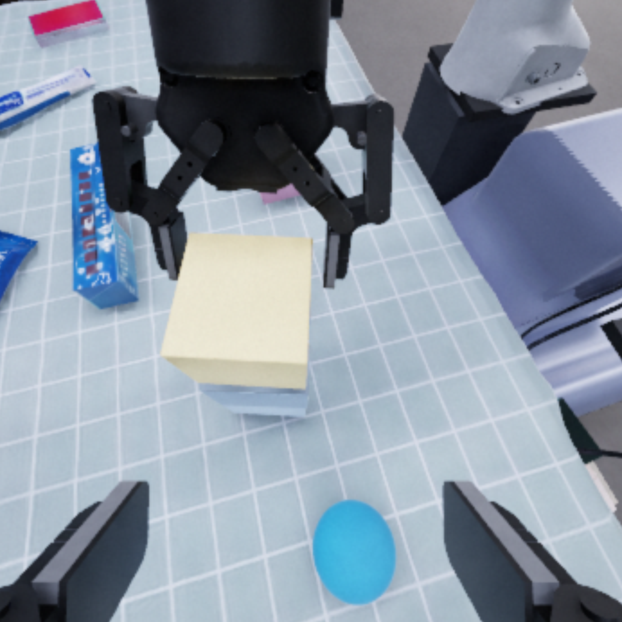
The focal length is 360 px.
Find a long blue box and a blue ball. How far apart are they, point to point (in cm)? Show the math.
Long blue box: pixel (92, 245), depth ~ 38.2 cm
Blue ball: pixel (347, 554), depth ~ 25.0 cm
Difference across the image ~ 33.8 cm
Depth difference = 38.2 - 25.0 = 13.2 cm
Total distance = sqrt(difference across the image**2 + depth difference**2) = sqrt(33.8**2 + 13.2**2) = 36.3 cm
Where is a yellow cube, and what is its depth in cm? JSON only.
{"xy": [232, 324], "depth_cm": 17.6}
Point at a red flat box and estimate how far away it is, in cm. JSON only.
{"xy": [87, 15], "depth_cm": 65.8}
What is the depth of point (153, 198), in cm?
18.5
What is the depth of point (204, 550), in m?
0.301
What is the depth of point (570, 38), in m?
0.490
